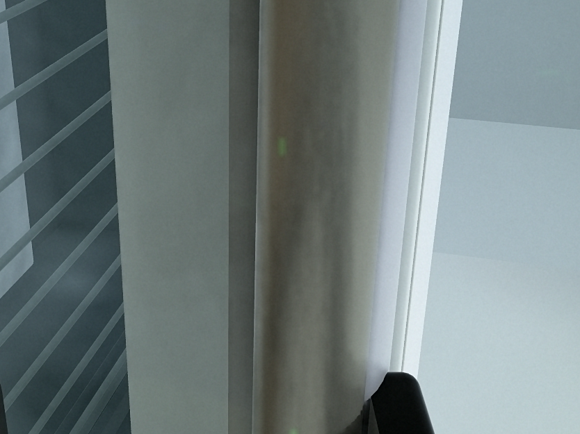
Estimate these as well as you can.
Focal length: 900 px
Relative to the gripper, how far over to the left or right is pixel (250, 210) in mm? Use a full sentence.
The left-right offset of pixel (250, 210) with respect to the end effector is 9 millimetres right.
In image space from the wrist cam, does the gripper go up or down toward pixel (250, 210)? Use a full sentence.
Judging by the wrist camera, the tool tip reaches alignment with pixel (250, 210) by moving up.
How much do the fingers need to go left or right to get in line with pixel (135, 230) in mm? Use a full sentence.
The lateral shift required before the jaws line up with pixel (135, 230) is 7 millimetres left.
